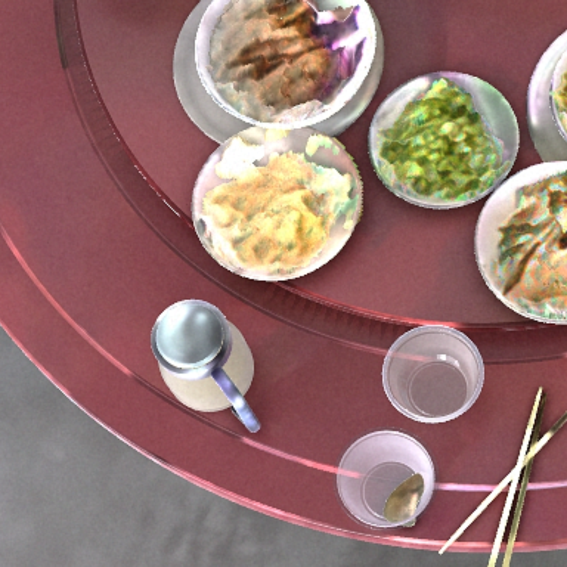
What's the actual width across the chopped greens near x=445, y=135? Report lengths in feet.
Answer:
0.5
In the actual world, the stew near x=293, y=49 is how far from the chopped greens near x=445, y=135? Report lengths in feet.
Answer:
0.7
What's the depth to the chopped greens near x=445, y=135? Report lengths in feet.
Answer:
7.4
